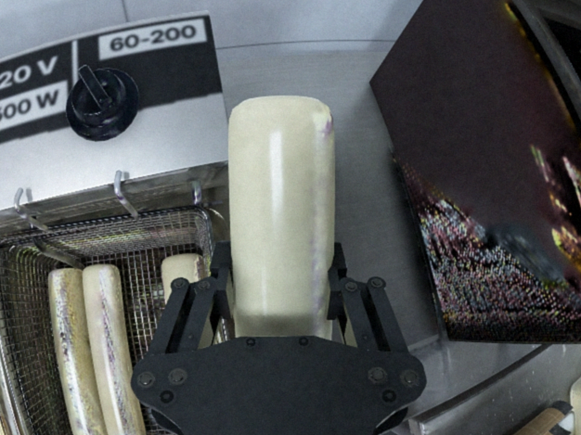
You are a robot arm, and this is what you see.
how far away is the spot at (149, 267) from the camera in this shot
Answer: 36.8 cm
How far is the spot at (429, 3) located from the brown roll at (543, 431)?
Answer: 68.0 cm
Depth of the pale yellow cylinder at (292, 207) from the viewer?
Answer: 12.7 cm
Distance between the fryer basket at (49, 228) and the spot at (533, 95) please
Answer: 44.1 cm
What's the camera depth reading for the spot at (522, 143)?
Answer: 30.7 cm
please estimate depth for the spot at (1, 372)
Answer: 23.8 cm
At what distance from the camera does the fryer basket at (49, 228) appear?
Answer: 23.4 cm
What's the range from the camera to the brown roll at (543, 431)?
Answer: 42.3 cm
